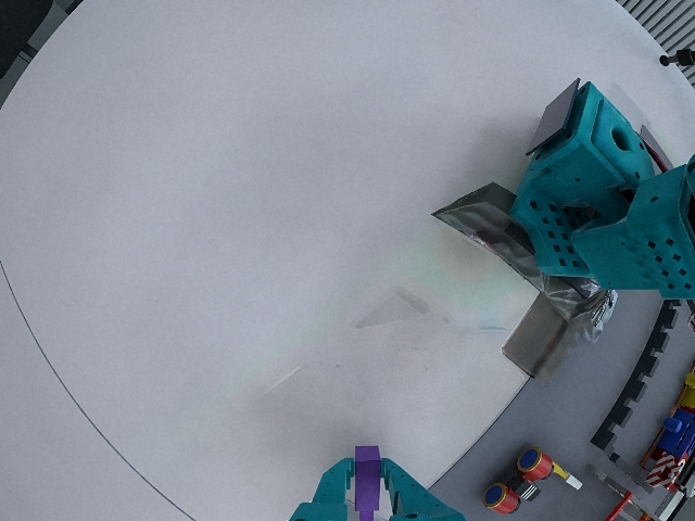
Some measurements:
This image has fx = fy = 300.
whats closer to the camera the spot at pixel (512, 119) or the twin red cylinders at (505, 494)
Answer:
The twin red cylinders at (505, 494).
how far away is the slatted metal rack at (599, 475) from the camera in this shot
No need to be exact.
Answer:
~14 cm.
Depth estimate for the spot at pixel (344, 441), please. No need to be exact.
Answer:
~17 cm.
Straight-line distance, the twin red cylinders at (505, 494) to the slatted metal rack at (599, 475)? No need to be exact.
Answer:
~10 cm.
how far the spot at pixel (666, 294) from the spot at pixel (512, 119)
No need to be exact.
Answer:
~16 cm.
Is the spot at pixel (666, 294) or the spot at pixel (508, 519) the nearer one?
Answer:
The spot at pixel (666, 294).
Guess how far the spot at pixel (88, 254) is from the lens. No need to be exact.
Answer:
~18 cm.
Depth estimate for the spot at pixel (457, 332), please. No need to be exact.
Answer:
~17 cm.
